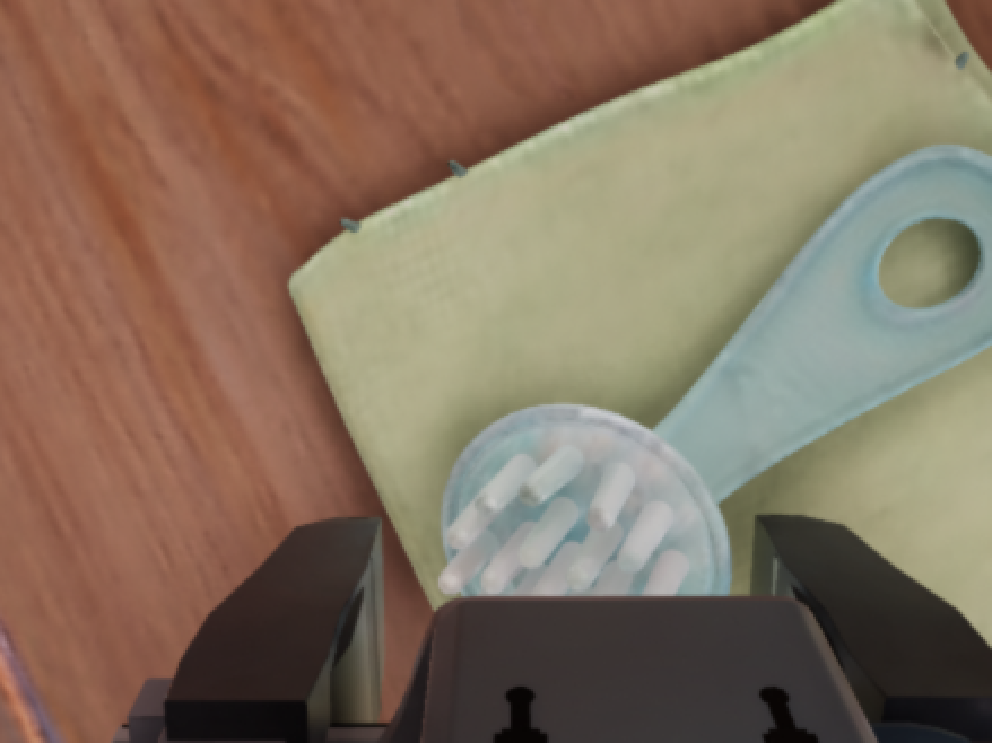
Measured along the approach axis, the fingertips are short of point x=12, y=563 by 2.7 centimeters.
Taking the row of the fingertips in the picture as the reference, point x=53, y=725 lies below it.
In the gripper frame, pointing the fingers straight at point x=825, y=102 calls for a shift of 3.7 centimeters to the right and 6.2 centimeters up.
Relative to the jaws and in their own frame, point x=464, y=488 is 1.4 centimeters to the left, 1.0 centimeters up and 0.6 centimeters forward.
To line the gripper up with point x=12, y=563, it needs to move 9.0 centimeters to the left.
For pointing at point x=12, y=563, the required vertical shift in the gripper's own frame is down.
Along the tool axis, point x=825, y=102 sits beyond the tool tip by 2.5 centimeters.
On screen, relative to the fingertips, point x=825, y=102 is higher.
